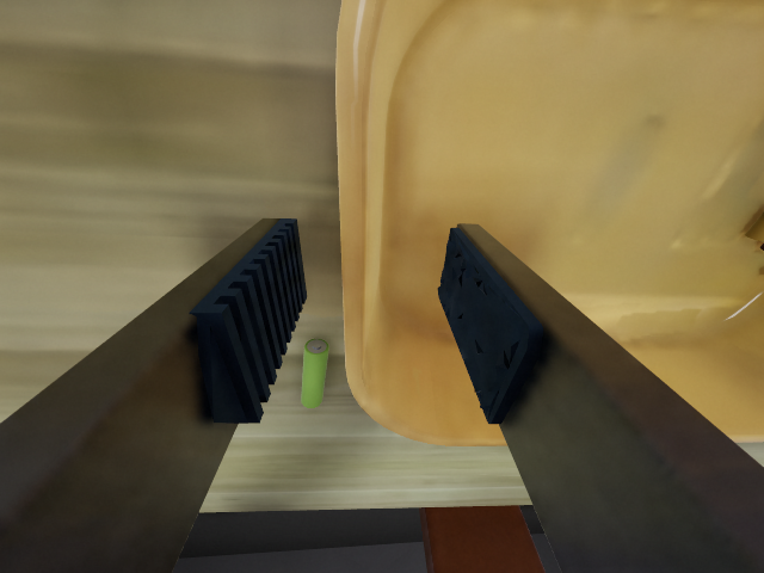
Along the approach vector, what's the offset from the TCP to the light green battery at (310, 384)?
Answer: The light green battery at (310, 384): 4.0 centimetres.
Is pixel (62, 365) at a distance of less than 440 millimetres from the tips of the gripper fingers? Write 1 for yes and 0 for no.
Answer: 1
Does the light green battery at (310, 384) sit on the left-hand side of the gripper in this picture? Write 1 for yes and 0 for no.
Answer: 1
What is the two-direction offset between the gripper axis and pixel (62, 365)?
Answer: The in-plane displacement from the gripper axis to pixel (62, 365) amounts to 19.3 centimetres left and 9.4 centimetres down.
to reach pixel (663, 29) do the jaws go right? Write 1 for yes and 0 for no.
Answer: 1
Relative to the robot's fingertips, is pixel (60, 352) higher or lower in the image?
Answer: In the image, pixel (60, 352) appears lower than the robot's fingertips.
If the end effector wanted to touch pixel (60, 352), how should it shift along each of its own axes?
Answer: Shift 18.8 centimetres left, 8.3 centimetres down and 5.3 centimetres forward.
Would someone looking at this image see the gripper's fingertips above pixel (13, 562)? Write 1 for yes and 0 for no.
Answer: 1.
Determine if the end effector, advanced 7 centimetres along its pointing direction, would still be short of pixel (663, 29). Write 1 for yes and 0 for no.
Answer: 0
